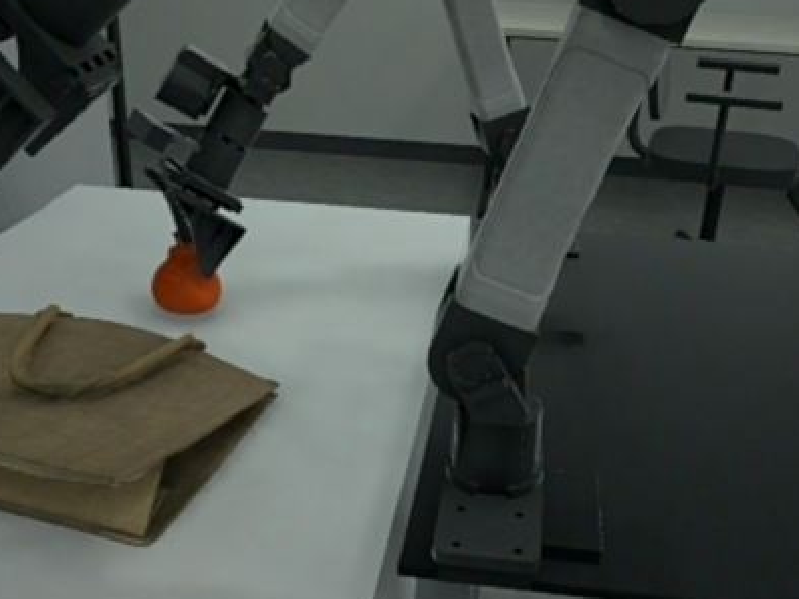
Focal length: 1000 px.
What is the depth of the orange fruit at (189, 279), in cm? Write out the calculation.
Real span ≈ 8.0 cm
Edge pixels: (159, 266), (221, 293)
Span in the image = √((221 - 159)² + (293 - 266)²) = 68 px
Distance from the camera = focal length × real span / span in the image = 1000 × 8.0 / 68 = 117.6 cm
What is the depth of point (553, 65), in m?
0.589
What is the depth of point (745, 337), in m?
1.051
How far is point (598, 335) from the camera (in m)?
1.041
